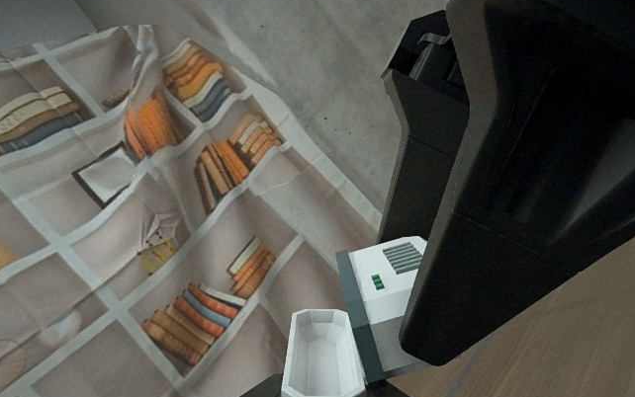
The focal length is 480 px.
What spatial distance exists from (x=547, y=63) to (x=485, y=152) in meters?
0.018

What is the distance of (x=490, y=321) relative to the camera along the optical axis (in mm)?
101

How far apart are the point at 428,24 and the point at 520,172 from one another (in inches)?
4.33

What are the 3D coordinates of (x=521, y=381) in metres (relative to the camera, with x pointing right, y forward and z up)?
(0.239, 0.562, -0.214)

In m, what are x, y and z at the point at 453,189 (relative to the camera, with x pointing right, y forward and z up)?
(0.027, 0.097, 0.002)

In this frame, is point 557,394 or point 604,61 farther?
point 557,394

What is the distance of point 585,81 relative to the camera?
0.285 ft

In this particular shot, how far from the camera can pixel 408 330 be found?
104 millimetres

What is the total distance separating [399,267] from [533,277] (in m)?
0.040

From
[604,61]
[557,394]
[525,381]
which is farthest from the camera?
[525,381]

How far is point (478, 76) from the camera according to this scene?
8.9 cm

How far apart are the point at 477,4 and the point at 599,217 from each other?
4.6 centimetres

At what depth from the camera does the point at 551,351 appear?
0.576 metres

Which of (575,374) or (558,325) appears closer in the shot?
(575,374)

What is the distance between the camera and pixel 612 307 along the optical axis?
0.568 m

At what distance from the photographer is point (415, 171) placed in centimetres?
17.0

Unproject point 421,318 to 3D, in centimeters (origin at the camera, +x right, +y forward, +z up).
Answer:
(2.2, 10.3, -2.6)

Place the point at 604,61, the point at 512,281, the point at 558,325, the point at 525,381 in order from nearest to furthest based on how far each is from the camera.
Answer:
the point at 604,61, the point at 512,281, the point at 525,381, the point at 558,325

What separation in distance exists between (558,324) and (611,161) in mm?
613

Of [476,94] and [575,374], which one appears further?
[575,374]

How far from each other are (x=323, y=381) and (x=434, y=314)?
47 mm

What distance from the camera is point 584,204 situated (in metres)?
0.091

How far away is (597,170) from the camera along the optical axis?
0.091m
